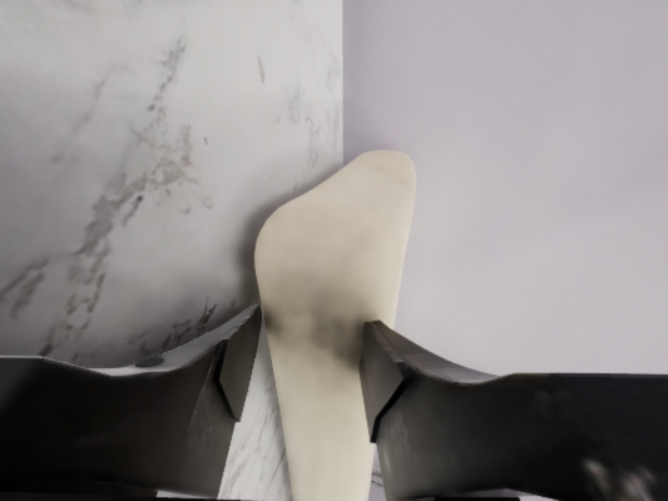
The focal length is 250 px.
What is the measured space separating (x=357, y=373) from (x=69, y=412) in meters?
0.117

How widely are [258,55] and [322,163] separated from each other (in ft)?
0.388

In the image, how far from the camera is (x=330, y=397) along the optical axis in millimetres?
143

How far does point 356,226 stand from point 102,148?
8.8 cm

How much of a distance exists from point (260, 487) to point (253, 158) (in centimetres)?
24.1

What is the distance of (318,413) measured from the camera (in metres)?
0.153

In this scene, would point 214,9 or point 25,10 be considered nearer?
point 25,10

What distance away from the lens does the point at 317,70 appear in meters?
0.207

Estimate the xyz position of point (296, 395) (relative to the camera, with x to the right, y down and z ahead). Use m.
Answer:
(-0.024, 0.088, 0.153)

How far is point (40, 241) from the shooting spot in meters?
0.056

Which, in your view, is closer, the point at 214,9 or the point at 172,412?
the point at 172,412

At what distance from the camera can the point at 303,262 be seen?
0.107 metres

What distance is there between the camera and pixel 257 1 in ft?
0.408

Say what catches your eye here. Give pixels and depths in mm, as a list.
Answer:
- cream pillow (346, 247): 105 mm

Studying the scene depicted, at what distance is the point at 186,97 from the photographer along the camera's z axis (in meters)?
0.091

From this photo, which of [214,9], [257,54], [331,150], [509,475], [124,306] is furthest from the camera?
[331,150]

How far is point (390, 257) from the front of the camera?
11.0 cm

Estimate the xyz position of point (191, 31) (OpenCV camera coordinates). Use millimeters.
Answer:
(-54, -82, 90)
